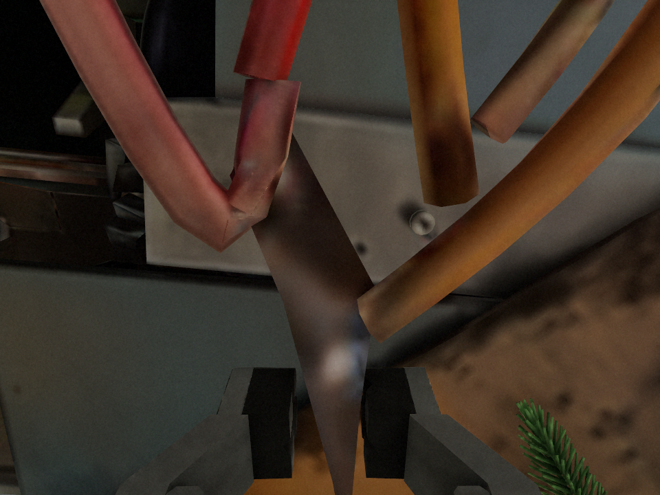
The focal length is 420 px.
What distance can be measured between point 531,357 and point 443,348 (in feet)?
0.12

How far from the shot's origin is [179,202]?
0.242 feet

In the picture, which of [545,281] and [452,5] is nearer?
[452,5]

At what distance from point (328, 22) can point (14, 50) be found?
80.3 centimetres

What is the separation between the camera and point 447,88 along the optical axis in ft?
0.22

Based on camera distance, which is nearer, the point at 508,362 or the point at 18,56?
the point at 508,362

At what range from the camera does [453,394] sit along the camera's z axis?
18.2 centimetres

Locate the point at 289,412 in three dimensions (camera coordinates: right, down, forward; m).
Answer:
(-0.008, 0.033, 0.085)

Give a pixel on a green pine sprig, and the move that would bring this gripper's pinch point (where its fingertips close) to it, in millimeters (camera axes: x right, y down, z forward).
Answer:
(540, 441), offset (87, 46, 70)

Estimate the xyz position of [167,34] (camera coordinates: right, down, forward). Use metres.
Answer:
(-0.059, -0.078, 0.154)

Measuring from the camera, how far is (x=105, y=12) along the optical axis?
66mm

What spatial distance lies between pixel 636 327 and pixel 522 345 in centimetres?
4.5

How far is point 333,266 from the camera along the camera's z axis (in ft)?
0.28

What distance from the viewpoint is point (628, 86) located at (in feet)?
0.21

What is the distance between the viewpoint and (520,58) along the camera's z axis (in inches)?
3.08

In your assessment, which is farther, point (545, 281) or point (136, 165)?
point (545, 281)

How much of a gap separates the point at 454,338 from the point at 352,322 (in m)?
0.10

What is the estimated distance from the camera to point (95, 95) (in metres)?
0.07
